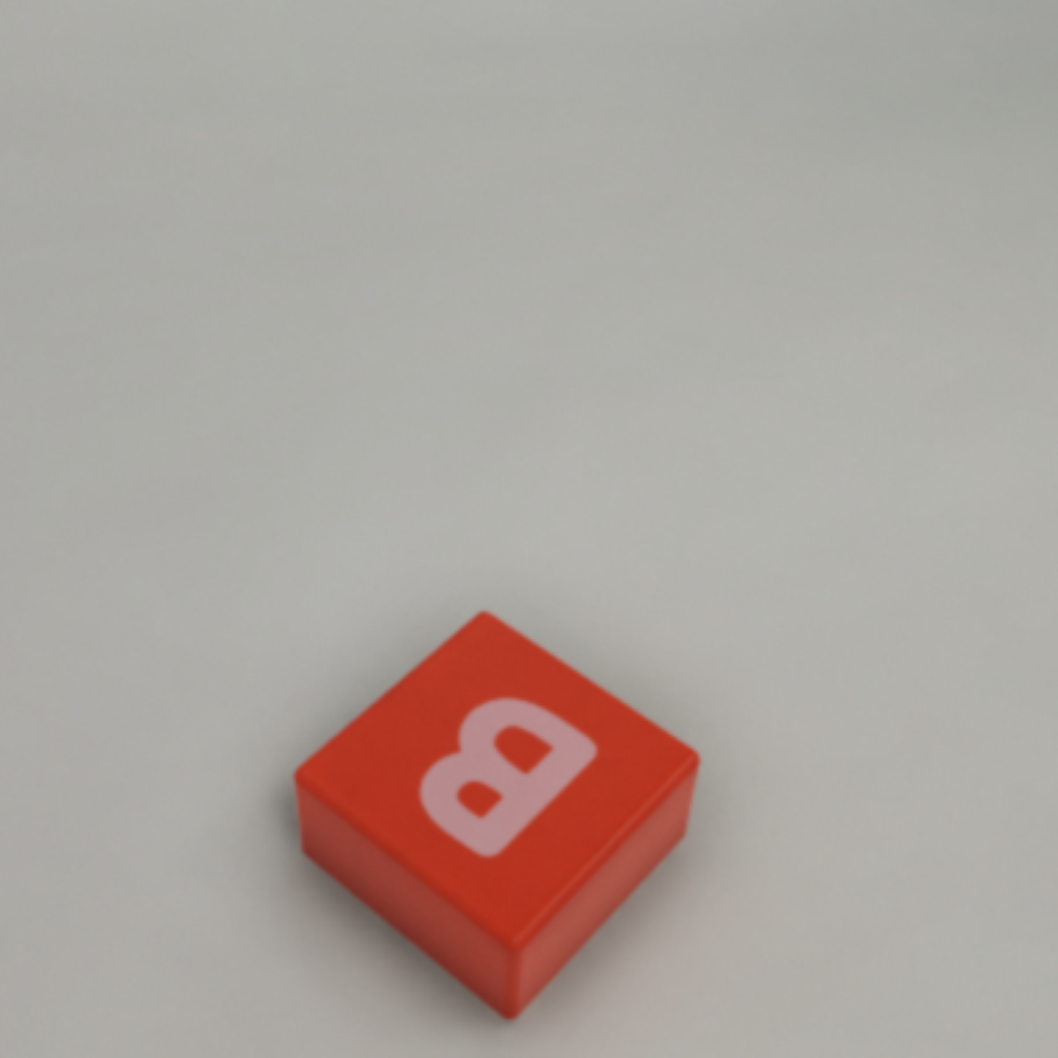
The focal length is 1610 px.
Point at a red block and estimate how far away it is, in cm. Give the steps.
Location: (506, 875)
Endpoints: (375, 701), (622, 903)
Size in the image = sqrt((622 - 375)^2 + (903 - 701)^2) = 319 px
True size ≈ 3.2 cm
Distance from the camera = focal length * true size / size in the image = 1610 * 3.2 / 319 = 16.2 cm
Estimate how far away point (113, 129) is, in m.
0.270
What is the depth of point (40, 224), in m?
0.251
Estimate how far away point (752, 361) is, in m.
0.229
